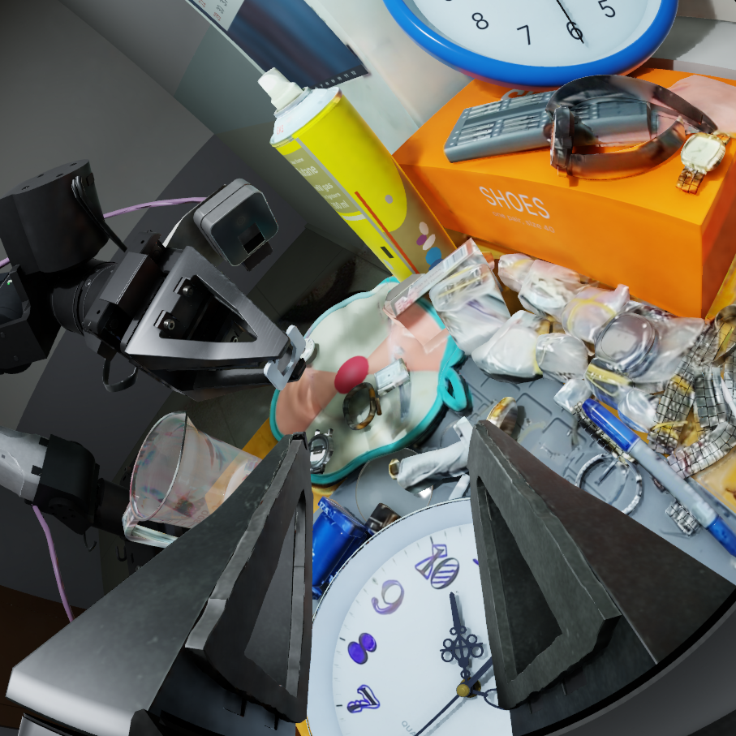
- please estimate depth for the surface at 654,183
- Approximately 17.6 cm.
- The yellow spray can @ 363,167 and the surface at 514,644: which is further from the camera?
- The yellow spray can @ 363,167.
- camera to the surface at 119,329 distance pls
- Approximately 19.5 cm.
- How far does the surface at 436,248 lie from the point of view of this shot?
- Approximately 34.6 cm.
